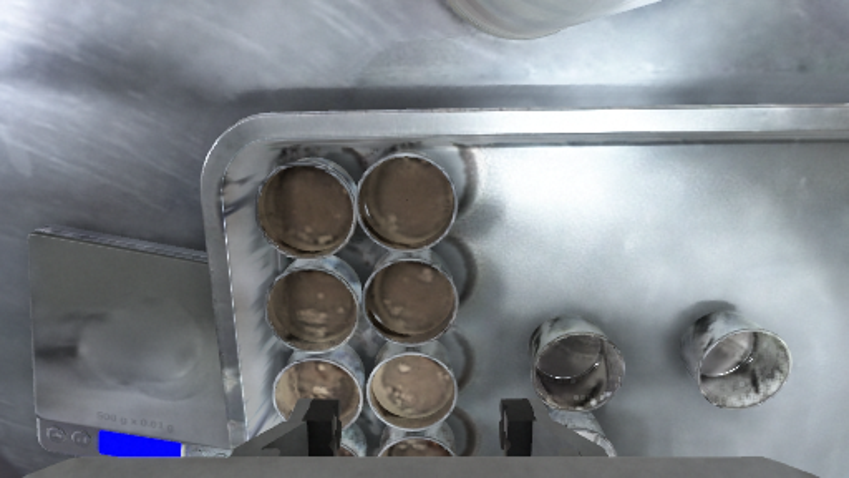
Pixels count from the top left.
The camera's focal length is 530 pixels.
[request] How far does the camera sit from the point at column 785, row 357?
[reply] 240 millimetres
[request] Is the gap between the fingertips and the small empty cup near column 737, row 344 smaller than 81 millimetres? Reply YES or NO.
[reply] NO
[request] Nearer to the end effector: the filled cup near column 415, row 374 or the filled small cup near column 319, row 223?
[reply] the filled cup
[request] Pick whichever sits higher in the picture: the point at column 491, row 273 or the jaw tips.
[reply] the point at column 491, row 273
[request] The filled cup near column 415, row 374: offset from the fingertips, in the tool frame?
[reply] 3 millimetres left, then 14 millimetres down, then 60 millimetres forward
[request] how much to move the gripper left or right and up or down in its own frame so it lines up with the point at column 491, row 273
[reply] 34 millimetres right, then 33 millimetres up
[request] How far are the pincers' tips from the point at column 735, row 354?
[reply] 174 millimetres
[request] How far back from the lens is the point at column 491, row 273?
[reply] 252 millimetres
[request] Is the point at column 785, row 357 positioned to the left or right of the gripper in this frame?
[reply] right
